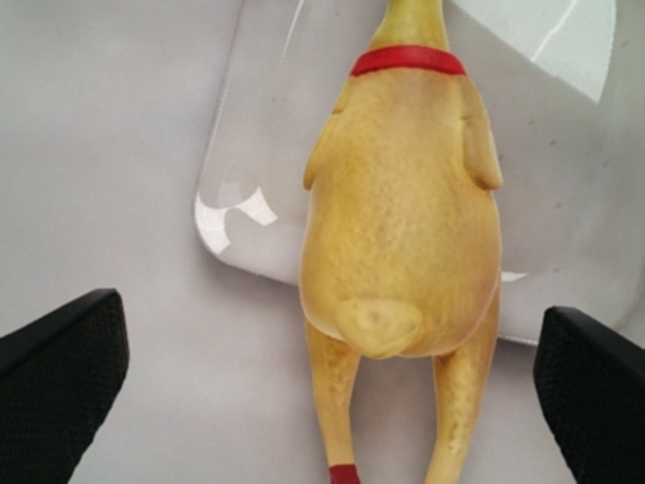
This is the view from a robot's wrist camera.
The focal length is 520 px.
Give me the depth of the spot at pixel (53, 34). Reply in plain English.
Estimated at 36 cm.

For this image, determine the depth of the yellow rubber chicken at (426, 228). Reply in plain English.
It's 19 cm away.

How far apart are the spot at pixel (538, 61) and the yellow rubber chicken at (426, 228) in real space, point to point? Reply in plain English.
Around 14 cm.

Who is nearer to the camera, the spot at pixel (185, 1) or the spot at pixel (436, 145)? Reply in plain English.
The spot at pixel (436, 145) is in front.

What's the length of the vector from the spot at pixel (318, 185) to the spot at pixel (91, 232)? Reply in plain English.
About 19 cm.

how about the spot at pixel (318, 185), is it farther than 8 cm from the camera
yes

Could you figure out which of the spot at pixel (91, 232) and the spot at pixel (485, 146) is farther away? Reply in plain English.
The spot at pixel (91, 232) is deeper.

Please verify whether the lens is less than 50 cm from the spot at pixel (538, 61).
yes

